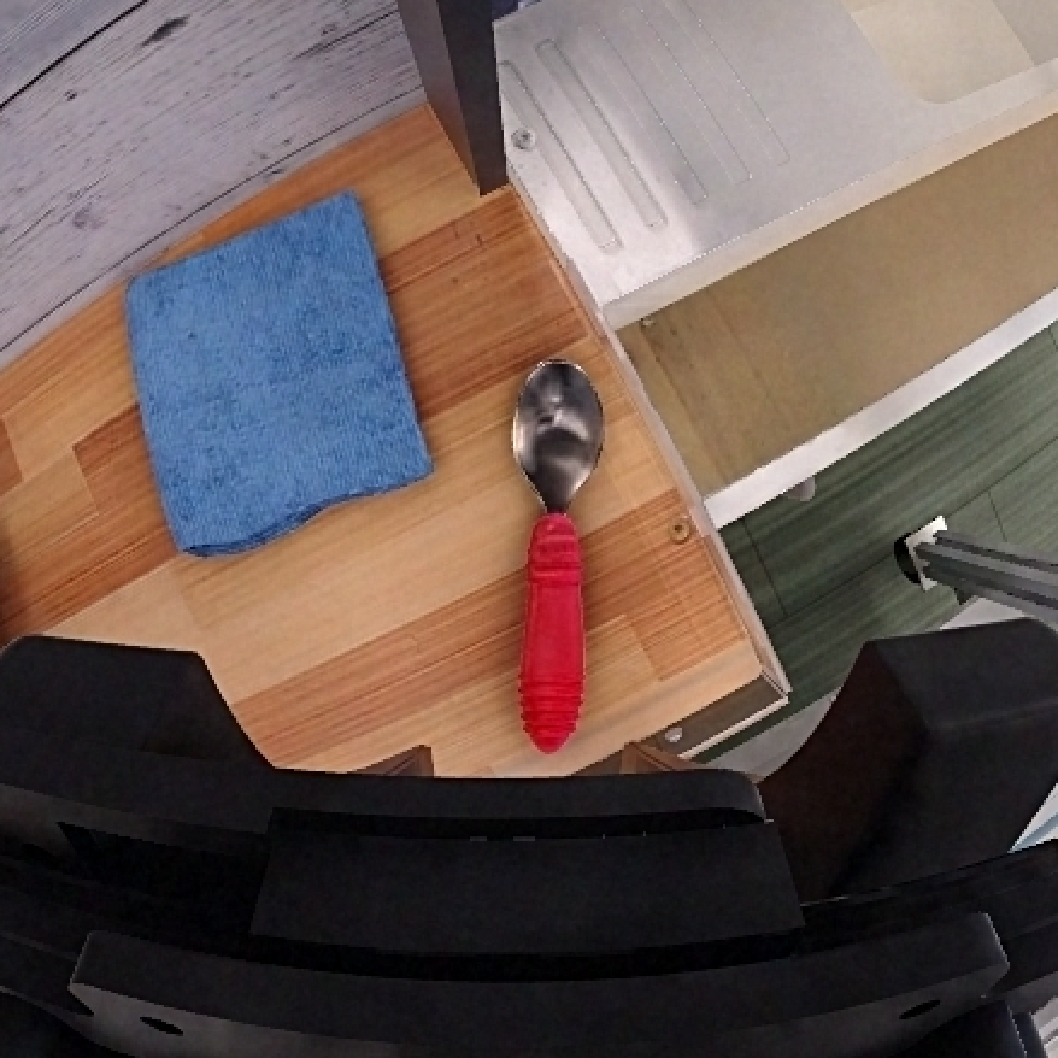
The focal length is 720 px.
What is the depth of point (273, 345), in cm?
24.5
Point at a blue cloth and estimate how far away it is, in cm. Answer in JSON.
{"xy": [266, 316], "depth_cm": 24.5}
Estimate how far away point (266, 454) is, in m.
0.244
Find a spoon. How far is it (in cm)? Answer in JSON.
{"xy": [560, 422], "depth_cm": 24.3}
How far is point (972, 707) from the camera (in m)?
0.041
